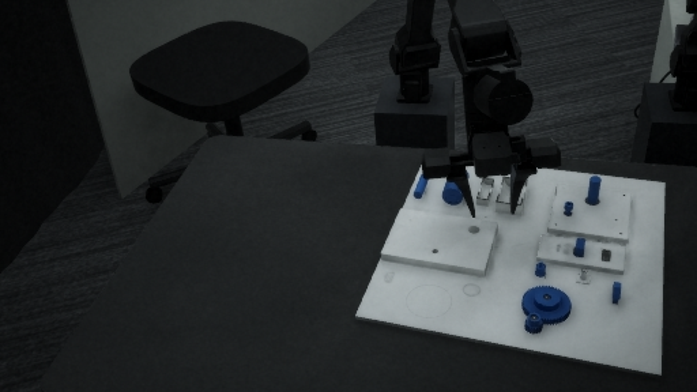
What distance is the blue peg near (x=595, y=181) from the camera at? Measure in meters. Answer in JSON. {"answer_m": 1.08}
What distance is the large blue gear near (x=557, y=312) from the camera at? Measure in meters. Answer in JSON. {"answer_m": 0.94}
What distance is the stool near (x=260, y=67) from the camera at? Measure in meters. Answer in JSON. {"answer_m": 2.16}
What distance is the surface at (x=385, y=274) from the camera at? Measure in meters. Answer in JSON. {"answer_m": 1.04}
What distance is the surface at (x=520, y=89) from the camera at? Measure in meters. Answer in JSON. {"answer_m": 0.89}
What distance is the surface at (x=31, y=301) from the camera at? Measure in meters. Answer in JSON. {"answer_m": 2.16}
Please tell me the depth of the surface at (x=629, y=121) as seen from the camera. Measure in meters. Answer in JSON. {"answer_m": 2.60}
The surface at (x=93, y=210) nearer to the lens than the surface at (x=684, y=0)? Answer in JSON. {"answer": false}
